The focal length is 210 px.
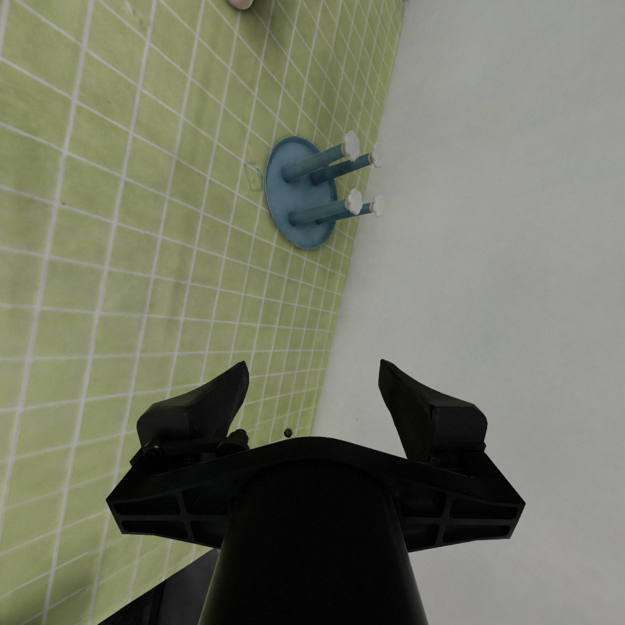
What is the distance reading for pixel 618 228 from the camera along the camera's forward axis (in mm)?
269

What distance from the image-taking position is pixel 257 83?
30.3 cm

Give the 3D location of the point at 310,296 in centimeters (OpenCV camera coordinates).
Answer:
(-0.5, -3.5, 45.4)

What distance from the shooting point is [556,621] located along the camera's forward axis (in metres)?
0.257

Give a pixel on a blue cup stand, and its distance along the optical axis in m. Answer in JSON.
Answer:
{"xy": [299, 170], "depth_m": 0.329}

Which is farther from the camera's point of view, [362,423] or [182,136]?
[362,423]

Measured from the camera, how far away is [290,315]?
16.63 inches

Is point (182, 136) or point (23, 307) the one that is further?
point (182, 136)

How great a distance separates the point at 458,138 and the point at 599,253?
0.311 meters

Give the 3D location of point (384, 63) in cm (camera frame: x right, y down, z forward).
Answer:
(17.4, -60.4, 50.6)

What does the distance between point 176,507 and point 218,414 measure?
0.038 m

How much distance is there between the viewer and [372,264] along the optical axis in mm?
495

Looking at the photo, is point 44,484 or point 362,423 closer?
point 44,484

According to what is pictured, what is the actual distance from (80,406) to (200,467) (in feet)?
0.865

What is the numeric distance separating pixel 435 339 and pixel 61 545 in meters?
0.569

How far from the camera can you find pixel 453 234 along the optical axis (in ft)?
1.287

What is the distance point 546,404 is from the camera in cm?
28.7

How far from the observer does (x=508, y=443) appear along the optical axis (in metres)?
0.306
